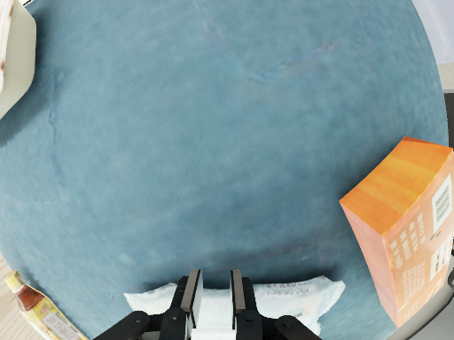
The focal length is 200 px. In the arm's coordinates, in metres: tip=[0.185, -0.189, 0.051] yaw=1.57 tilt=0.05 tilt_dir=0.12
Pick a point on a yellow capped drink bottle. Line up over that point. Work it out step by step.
Yellow capped drink bottle: at (68, 325)
Where the gripper would land: (217, 259)
Gap right in the picture ≈ -0.258 m
Gap up in the picture ≈ -0.194 m
Picture right, in the arm's axes = (cos(yaw), sin(yaw)) = (cos(1.57), sin(1.57)) = (0.001, 1.000)
Picture up, in the arm's axes = (-sin(yaw), cos(yaw)) = (-1.000, 0.001)
Move = gap right × picture right + gap up × picture up = -0.258 × (0.001, 1.000) + (-0.194) × (-1.000, 0.001) = (0.194, -0.258) m
Goal = tip + move = (0.185, -0.189) + (0.194, -0.258) = (0.379, -0.447) m
Distance to move = √(0.194² + (-0.258)²) = 0.323 m
Lined up to begin with (within 0.02 m)? 0.323 ≥ 0.02, so no
